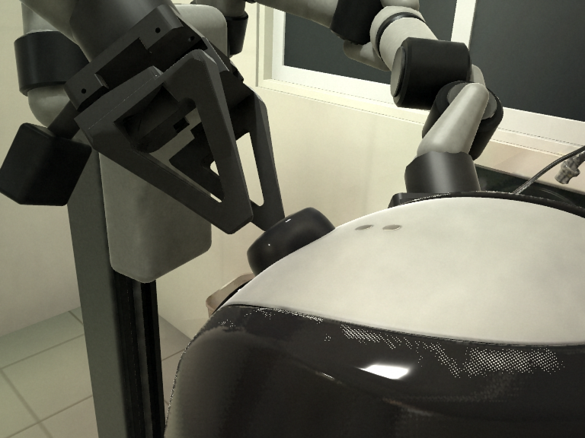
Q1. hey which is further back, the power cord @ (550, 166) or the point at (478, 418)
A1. The power cord @ (550, 166)

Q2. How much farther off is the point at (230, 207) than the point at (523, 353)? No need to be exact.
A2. Around 10 cm

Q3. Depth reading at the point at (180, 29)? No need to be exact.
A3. Around 24 cm

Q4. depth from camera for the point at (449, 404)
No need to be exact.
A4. Around 14 cm

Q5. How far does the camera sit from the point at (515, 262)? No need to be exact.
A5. Around 20 cm

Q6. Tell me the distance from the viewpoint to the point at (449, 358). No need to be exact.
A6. Around 15 cm

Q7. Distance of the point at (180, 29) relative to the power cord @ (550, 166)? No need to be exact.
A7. Around 39 cm

